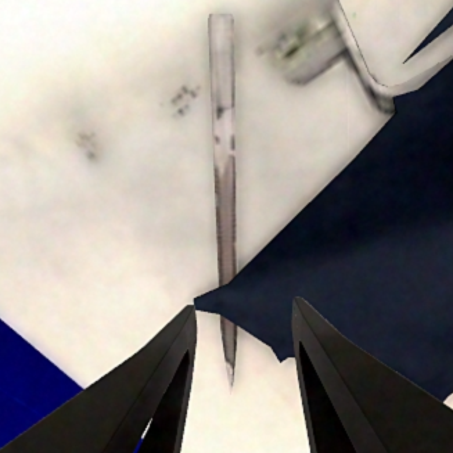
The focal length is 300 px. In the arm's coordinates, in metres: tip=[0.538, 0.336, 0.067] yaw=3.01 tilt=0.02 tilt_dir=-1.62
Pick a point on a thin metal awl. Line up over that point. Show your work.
Thin metal awl: pixel (222, 155)
Where the gripper would land: (245, 236)
Gap right in the picture ≈ -0.011 m
Gap up in the picture ≈ 0.047 m
Picture right, in the arm's axes = (cos(yaw), sin(yaw)) = (cos(3.01), sin(3.01)) = (-0.991, 0.131)
Picture up, in the arm's axes = (-sin(yaw), cos(yaw)) = (-0.131, -0.991)
Move = gap right · picture right + gap up · picture up = -0.011 · (-0.991, 0.131) + 0.047 · (-0.131, -0.991) = (0.005, -0.048) m
Goal = tip + move = (0.538, 0.336) + (0.005, -0.048) = (0.543, 0.288) m
Distance to move = √(0.005² + (-0.048)²) = 0.048 m
Already lined up (within 0.02 m)? 0.048 ≥ 0.02, so no
